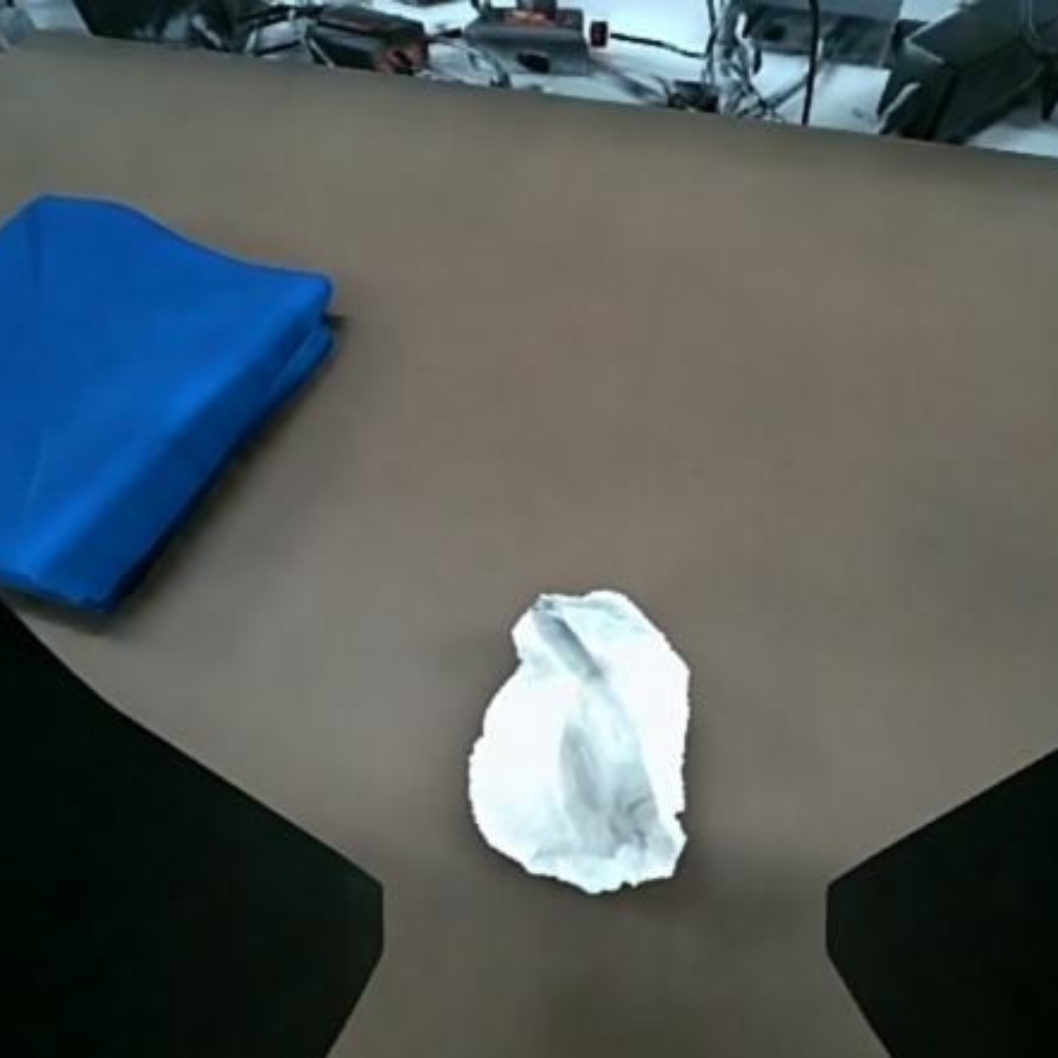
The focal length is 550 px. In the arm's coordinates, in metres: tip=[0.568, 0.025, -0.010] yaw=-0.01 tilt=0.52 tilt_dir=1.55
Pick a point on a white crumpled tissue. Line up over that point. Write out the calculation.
White crumpled tissue: at (566, 714)
Going straight down, the gripper lands at: (597, 893)
Gap right in the picture ≈ -0.009 m
Gap up in the picture ≈ 0.047 m
Picture right, in the arm's axes = (cos(yaw), sin(yaw)) = (cos(-0.01), sin(-0.01)) = (1.000, -0.010)
Picture up, in the arm's axes = (-sin(yaw), cos(yaw)) = (0.010, 1.000)
Move = gap right × picture right + gap up × picture up = -0.009 × (1.000, -0.010) + 0.047 × (0.010, 1.000) = (-0.009, 0.047) m
Target = tip + move = (0.568, 0.025) + (-0.009, 0.047) = (0.559, 0.072) m
Distance to move = √((-0.009)² + 0.047²) = 0.048 m
Already lined up (within 0.02 m)? 0.048 ≥ 0.02, so no
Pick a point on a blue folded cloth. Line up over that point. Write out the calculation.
Blue folded cloth: at (34, 381)
Going straight down, the gripper lands at: (597, 893)
Gap right in the picture ≈ -0.232 m
Gap up in the picture ≈ 0.184 m
Picture right, in the arm's axes = (cos(yaw), sin(yaw)) = (cos(-0.01), sin(-0.01)) = (1.000, -0.010)
Picture up, in the arm's axes = (-sin(yaw), cos(yaw)) = (0.010, 1.000)
Move = gap right × picture right + gap up × picture up = -0.232 × (1.000, -0.010) + 0.184 × (0.010, 1.000) = (-0.230, 0.186) m
Target = tip + move = (0.568, 0.025) + (-0.230, 0.186) = (0.338, 0.211) m
Distance to move = √((-0.230)² + 0.186²) = 0.296 m
Already lined up (within 0.02 m)? 0.296 ≥ 0.02, so no
